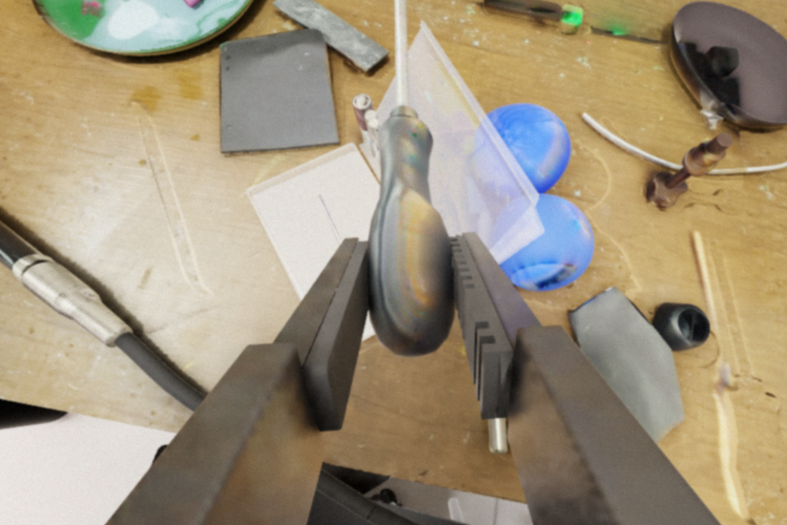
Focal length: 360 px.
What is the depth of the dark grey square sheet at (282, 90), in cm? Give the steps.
Actual size: about 6.3 cm
Edge pixels: (219, 97), (331, 85)
Size in pixels = sqrt((331 - 219)^2 + (97 - 85)^2) = 113 px
Depth = focal length * actual size / size in pixels = 360 * 6.3 / 113 = 20.1 cm
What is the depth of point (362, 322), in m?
0.073
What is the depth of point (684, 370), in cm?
18.0
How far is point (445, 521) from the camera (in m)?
0.539
